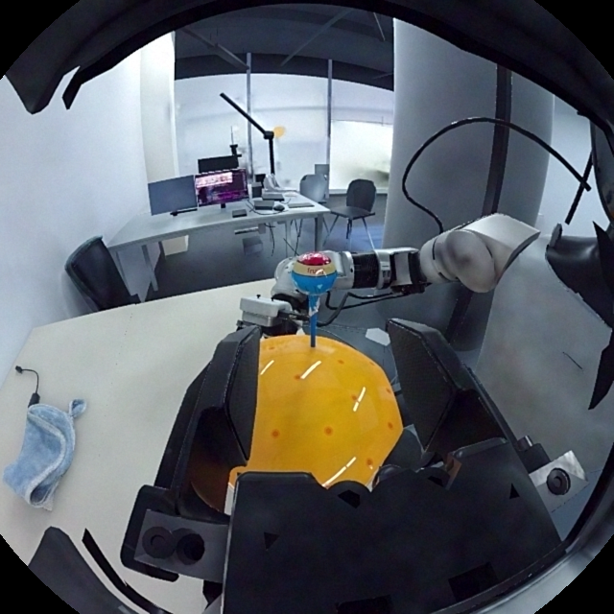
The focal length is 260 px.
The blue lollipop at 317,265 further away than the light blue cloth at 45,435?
no
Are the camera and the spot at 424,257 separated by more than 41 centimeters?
no
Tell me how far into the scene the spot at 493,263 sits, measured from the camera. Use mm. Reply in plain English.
Seen from the camera, the spot at 493,263 lies at a depth of 199 millimeters.
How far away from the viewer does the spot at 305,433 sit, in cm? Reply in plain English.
The range from the camera to the spot at 305,433 is 13.4 centimeters.
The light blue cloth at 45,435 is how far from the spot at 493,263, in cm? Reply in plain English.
A straight line from the spot at 493,263 to the light blue cloth at 45,435 would be 67.0 centimeters long.
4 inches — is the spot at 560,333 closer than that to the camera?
no
